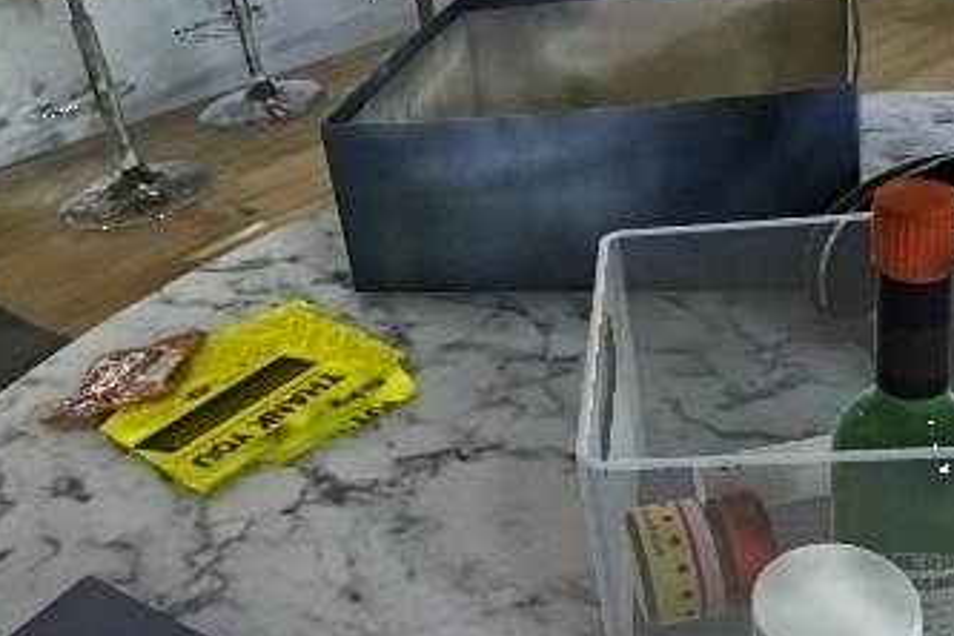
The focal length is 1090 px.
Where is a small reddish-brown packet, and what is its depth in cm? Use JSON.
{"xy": [159, 359], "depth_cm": 64.4}
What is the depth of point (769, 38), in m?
0.832
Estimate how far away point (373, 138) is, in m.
0.641
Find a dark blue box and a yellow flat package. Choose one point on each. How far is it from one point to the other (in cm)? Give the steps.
Dark blue box: pixel (471, 204), depth ≈ 64.5 cm
Yellow flat package: pixel (293, 391), depth ≈ 60.2 cm
Gap across the image ≈ 14.2 cm
Depth gap = 64.5 − 60.2 = 4.3 cm
Distance = √(gap across the image² + depth gap²) = √(14.2² + 4.3²) = 14.8 cm
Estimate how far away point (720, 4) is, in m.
0.833
